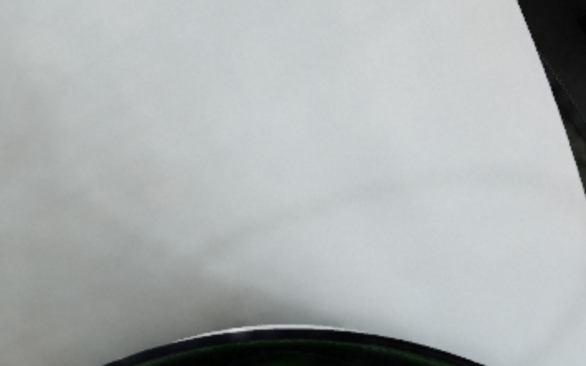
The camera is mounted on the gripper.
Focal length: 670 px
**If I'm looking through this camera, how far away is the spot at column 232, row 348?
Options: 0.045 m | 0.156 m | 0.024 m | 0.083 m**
0.156 m

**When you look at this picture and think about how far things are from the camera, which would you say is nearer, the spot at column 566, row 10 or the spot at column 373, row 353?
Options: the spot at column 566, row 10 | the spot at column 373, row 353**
the spot at column 373, row 353

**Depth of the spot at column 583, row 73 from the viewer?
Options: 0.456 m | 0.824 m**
0.824 m

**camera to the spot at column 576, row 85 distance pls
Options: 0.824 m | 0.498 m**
0.824 m

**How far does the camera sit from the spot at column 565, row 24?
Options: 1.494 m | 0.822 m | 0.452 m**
0.822 m

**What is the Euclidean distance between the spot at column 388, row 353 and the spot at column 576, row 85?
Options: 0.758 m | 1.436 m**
0.758 m

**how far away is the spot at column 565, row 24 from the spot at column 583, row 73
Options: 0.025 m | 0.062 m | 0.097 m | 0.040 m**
0.062 m

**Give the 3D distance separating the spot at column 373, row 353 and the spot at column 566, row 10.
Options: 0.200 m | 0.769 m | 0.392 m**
0.769 m

